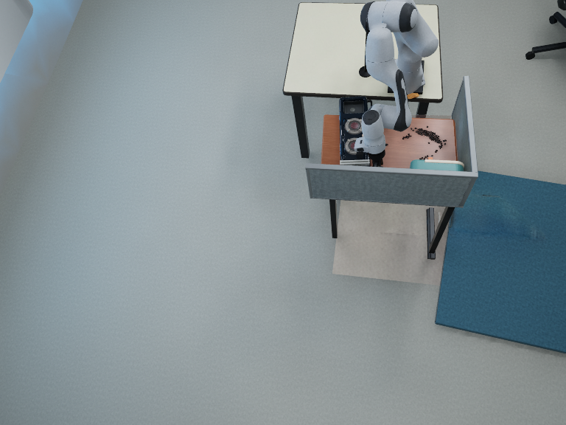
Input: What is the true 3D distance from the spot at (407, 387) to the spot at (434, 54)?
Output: Roughly 172 cm.
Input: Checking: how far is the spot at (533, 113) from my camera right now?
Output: Roughly 317 cm from the viewpoint.
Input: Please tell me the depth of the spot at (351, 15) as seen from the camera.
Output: About 273 cm from the camera.
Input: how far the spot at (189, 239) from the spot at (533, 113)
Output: ~232 cm
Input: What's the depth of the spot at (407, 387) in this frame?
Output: Close to 258 cm.
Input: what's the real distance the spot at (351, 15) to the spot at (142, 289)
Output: Close to 198 cm.
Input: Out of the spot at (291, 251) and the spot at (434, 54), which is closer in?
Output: The spot at (434, 54) is the nearer one.
